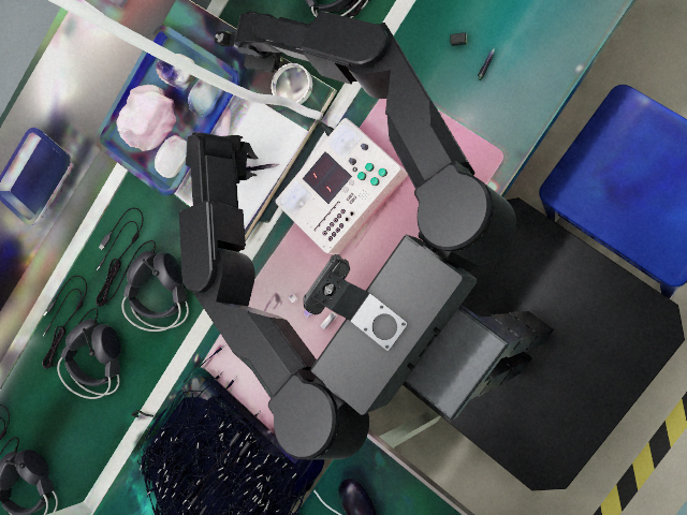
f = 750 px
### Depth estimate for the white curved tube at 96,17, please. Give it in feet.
The white curved tube at 96,17 sits about 3.4 ft away.

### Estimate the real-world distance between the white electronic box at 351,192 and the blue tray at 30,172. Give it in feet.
About 3.1 ft.

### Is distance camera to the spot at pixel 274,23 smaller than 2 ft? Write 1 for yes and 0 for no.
0

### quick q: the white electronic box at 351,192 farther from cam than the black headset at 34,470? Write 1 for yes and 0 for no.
0

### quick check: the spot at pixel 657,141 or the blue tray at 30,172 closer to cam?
It looks like the spot at pixel 657,141 is nearer.

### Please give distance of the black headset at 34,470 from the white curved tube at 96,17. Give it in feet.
4.2 ft

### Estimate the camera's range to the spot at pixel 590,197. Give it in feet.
The spot at pixel 590,197 sits about 5.7 ft away.

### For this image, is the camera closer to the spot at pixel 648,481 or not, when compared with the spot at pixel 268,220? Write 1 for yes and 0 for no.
0

